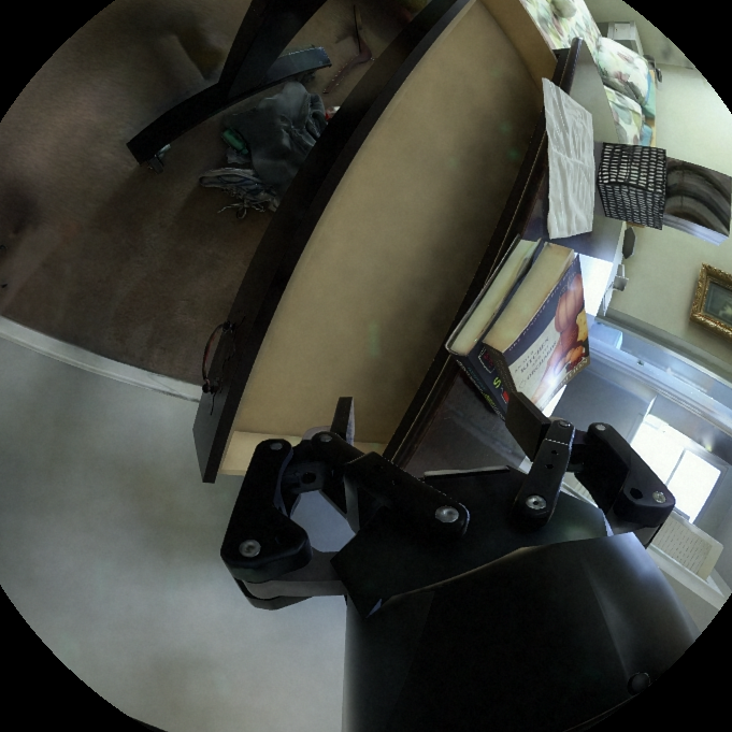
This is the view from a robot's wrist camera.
The z-distance from the camera to the book at (518, 255) is 253 mm.
From where the picture was taken, the tissue box at (675, 214) is about 247 mm away.
The camera is separated from the spot at pixel (288, 143) by 615 mm.
The camera sees the white square sheet at (573, 148) at a depth of 258 mm.
